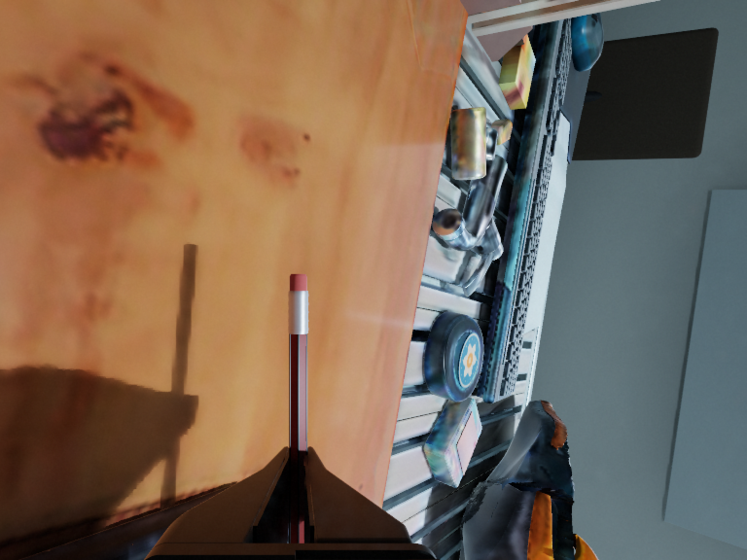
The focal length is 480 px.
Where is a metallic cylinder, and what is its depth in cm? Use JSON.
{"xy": [464, 138], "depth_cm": 37.1}
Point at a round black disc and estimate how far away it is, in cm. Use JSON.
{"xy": [453, 364], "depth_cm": 39.6}
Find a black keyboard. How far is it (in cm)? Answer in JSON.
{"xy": [547, 87], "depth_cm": 49.1}
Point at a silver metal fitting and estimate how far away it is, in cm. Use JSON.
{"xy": [457, 235], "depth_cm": 36.8}
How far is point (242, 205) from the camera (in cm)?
21.4
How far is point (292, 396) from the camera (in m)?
0.166
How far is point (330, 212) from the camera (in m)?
0.266
